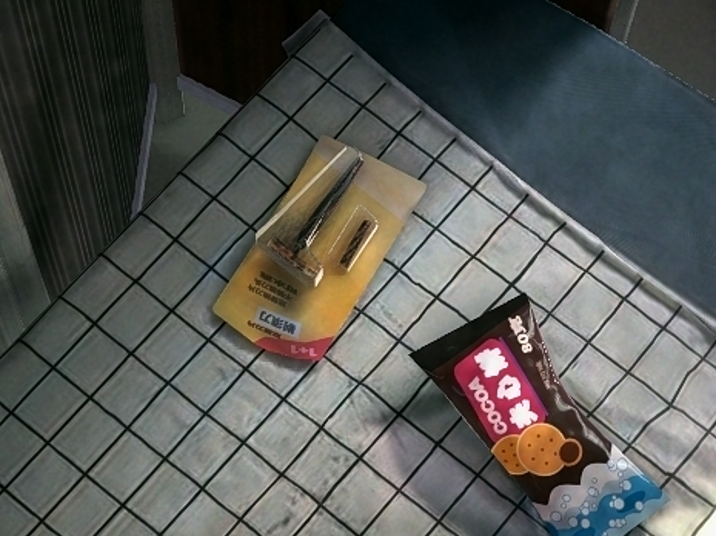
how far away is point (270, 358) from the camera in this shot
Write numbers in words. Answer: One hundred thirty-nine centimetres.
how far away is point (584, 65) from the camera in this shot
Write numbers in words. Answer: One hundred fifty-two centimetres.
how far away is the yellow carded tool package at (319, 271) from the camera in this shot
Write numbers in words. Answer: One hundred forty centimetres.
